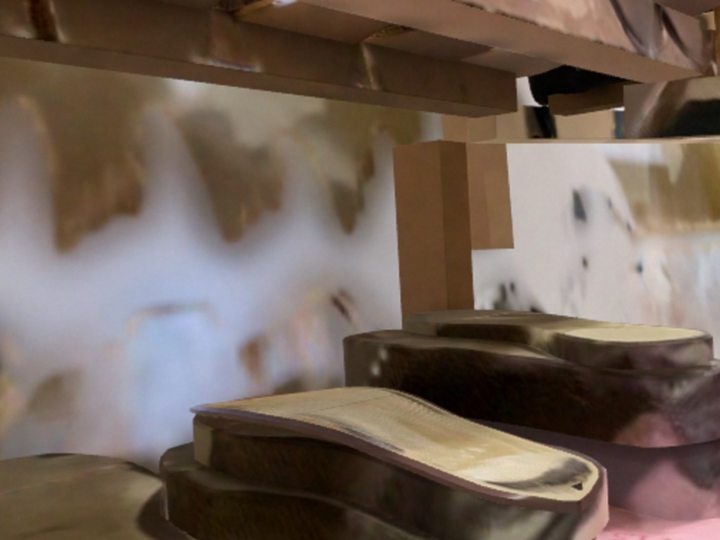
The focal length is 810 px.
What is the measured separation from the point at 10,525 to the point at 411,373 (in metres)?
0.193

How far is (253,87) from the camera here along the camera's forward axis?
1.453 feet

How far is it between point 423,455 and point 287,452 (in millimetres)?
86

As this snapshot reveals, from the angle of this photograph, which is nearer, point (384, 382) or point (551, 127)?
point (384, 382)

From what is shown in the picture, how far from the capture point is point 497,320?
1.475 ft

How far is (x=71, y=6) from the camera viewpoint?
0.350 metres

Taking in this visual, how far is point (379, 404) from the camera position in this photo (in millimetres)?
368

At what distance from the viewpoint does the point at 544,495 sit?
9.62 inches

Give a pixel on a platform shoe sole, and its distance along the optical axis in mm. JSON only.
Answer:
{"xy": [469, 461], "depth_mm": 280}

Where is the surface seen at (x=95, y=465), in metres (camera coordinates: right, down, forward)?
(-0.113, 0.085, 0.378)

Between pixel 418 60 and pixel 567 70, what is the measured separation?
144 millimetres

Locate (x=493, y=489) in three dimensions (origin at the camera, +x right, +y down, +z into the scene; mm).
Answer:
(42, 68, 249)

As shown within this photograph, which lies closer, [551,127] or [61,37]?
[61,37]

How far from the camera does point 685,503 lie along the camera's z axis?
31.4 cm

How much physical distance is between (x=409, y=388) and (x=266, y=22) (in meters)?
0.196

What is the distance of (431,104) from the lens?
509 millimetres

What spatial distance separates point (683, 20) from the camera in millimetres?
429

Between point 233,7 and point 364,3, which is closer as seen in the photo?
point 364,3
